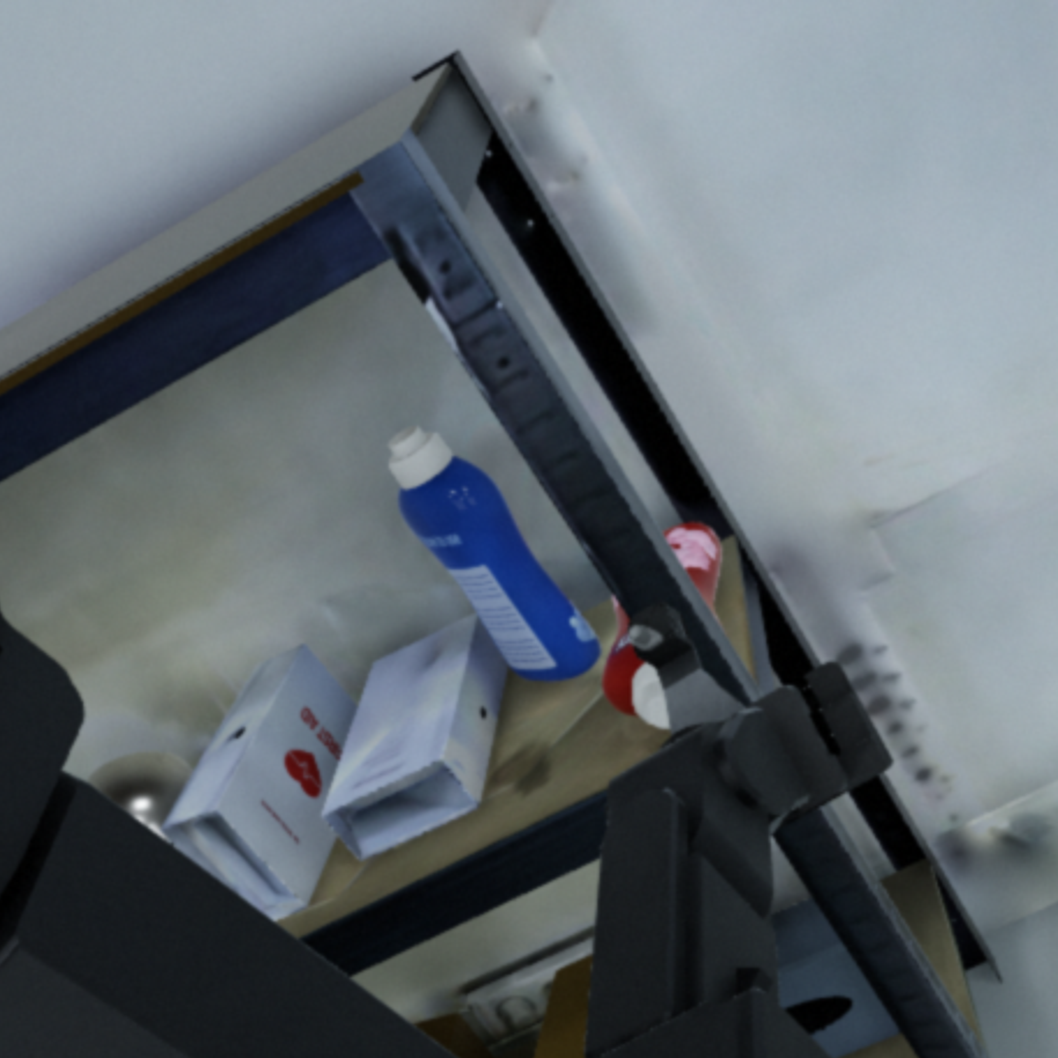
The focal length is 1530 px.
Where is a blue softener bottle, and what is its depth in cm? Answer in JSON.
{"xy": [491, 579], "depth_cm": 119.6}
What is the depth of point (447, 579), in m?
1.367
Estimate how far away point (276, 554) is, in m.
1.340
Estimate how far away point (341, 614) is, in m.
1.375
